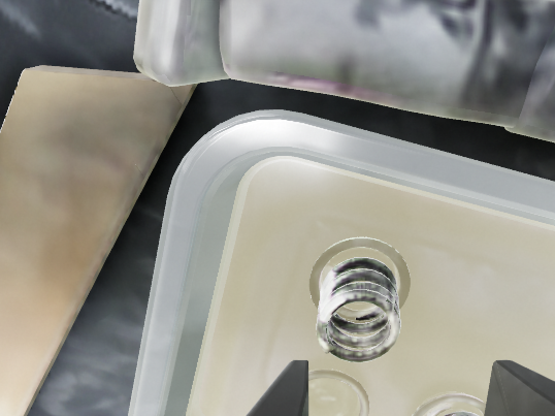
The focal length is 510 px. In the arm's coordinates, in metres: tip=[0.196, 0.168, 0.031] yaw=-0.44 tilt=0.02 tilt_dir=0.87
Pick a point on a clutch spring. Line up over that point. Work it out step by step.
Clutch spring: at (383, 291)
Going straight down, the gripper lands at: (372, 284)
Gap right in the image ~ 0.001 m
Gap up in the image ~ 0.004 m
Image right, in the arm's axes = (cos(yaw), sin(yaw)) = (cos(-0.44), sin(-0.44)) = (0.905, -0.426)
Image up, in the arm's axes = (-sin(yaw), cos(yaw)) = (0.426, 0.905)
Move = gap right * image right + gap up * image up = 0.001 * (0.905, -0.426) + 0.004 * (0.426, 0.905) = (0.003, 0.003) m
Target = tip + move = (0.196, 0.168) + (0.003, 0.003) = (0.199, 0.171) m
Distance to move = sqrt(0.003**2 + 0.003**2) = 0.004 m
Lined up already (within 0.02 m)? 0.004 < 0.02, so yes
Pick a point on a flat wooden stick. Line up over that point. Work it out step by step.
Flat wooden stick: at (14, 310)
Going straight down, the gripper lands at: (372, 284)
Gap right in the image ~ -0.090 m
Gap up in the image ~ -0.008 m
Image right, in the arm's axes = (cos(yaw), sin(yaw)) = (cos(-0.44), sin(-0.44)) = (0.905, -0.426)
Image up, in the arm's axes = (-sin(yaw), cos(yaw)) = (0.426, 0.905)
Move = gap right * image right + gap up * image up = -0.090 * (0.905, -0.426) + (-0.008) * (0.426, 0.905) = (-0.085, 0.031) m
Target = tip + move = (0.196, 0.168) + (-0.085, 0.031) = (0.111, 0.199) m
Distance to move = sqrt((-0.085)**2 + 0.031**2) = 0.090 m
Lined up already (within 0.02 m)? 0.090 >= 0.02, so no
